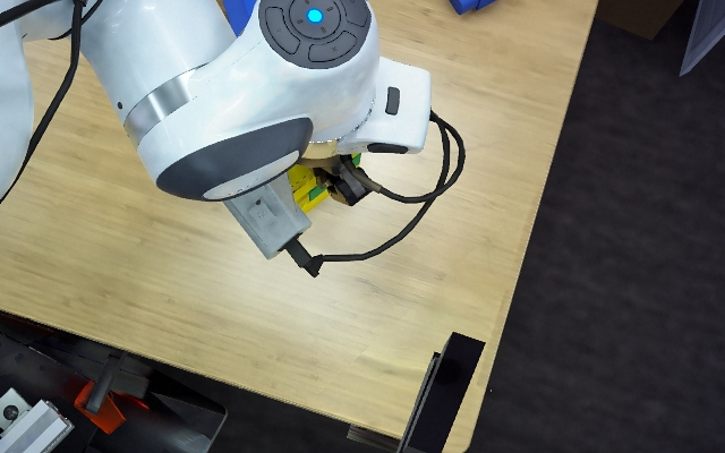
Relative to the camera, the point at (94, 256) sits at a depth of 42.6 inches.
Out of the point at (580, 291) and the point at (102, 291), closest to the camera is the point at (102, 291).
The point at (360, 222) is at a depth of 43.3 inches.
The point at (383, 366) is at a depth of 42.2 inches.
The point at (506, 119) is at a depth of 44.5 inches.
